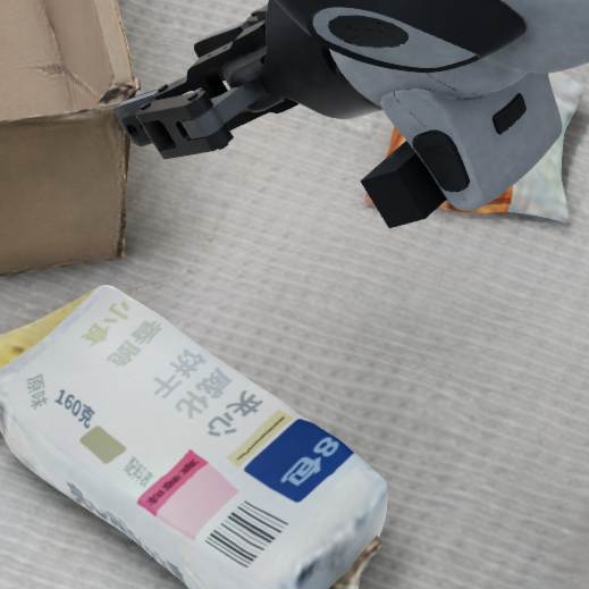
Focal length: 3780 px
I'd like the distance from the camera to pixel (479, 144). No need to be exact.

around 1.6 m

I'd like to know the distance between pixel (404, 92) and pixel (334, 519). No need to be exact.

around 0.2 m

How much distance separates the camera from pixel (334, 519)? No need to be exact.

around 1.7 m

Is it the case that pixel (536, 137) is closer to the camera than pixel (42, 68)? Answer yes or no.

yes

